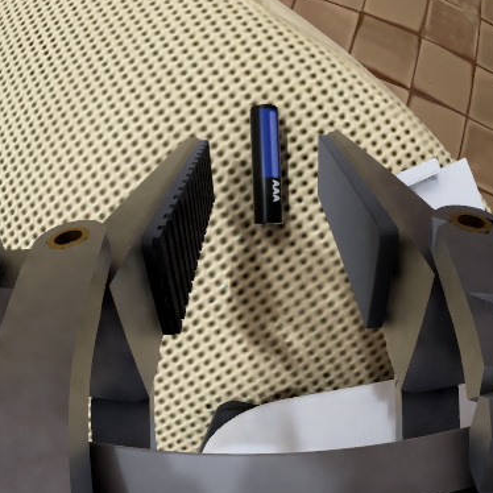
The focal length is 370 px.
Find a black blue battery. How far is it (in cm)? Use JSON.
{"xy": [264, 119], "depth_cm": 12.6}
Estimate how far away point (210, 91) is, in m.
0.138
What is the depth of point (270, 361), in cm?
13.7
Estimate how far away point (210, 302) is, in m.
0.138
